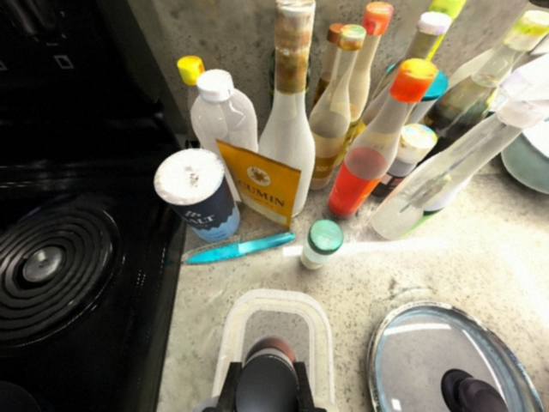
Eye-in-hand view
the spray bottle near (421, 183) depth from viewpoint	25.2cm
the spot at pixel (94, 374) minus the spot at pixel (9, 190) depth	-11.7cm
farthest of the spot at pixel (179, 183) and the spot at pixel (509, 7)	The spot at pixel (509, 7)
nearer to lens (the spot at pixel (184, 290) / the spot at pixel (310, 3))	The spot at pixel (310, 3)
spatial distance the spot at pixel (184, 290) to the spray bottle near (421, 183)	36.9cm
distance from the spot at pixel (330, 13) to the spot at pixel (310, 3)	22.5cm
